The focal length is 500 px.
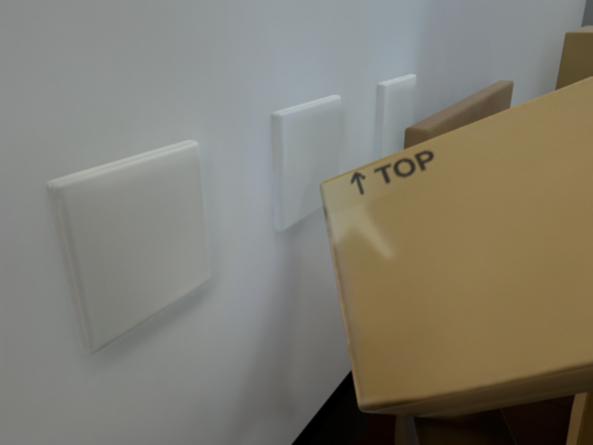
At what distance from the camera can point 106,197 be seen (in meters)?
0.230

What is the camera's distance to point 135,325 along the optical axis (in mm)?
262

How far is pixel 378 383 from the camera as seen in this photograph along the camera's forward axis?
11.41 inches

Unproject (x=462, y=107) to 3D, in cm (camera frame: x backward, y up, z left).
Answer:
(-62.6, 14.3, -20.8)

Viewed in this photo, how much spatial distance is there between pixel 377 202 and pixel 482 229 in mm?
71

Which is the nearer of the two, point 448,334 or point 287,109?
point 448,334

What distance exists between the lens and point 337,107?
1.317ft

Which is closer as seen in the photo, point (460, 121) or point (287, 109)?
point (287, 109)

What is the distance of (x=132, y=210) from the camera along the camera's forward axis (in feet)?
0.803

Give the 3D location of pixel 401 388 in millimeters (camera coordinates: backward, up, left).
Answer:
(-283, -94, -59)

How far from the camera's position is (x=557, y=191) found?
0.930 feet

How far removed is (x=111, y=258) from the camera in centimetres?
24.0

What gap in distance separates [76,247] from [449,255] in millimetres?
204

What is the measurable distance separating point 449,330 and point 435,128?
0.303 meters

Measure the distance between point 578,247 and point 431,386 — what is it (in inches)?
4.29

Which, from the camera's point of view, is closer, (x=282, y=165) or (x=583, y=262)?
(x=583, y=262)

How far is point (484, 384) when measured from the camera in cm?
26.5
